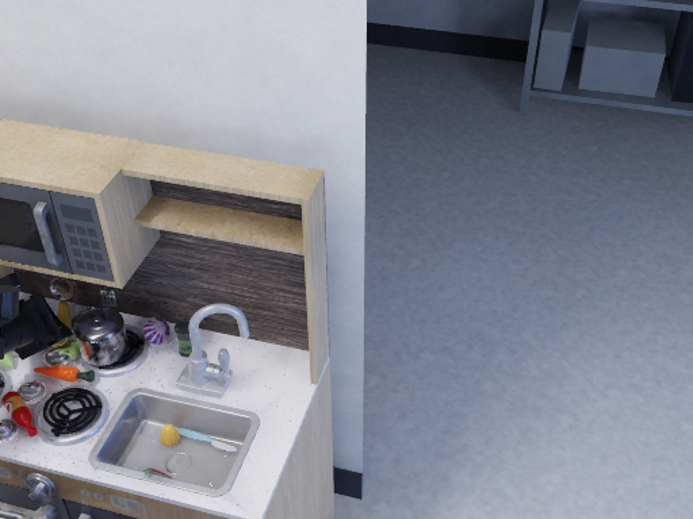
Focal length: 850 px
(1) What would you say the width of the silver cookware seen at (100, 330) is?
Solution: Something like 0.09m.
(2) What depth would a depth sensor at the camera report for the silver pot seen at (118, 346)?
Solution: Maybe 1.56m.
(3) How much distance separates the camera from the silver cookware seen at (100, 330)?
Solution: Depth: 1.57m.
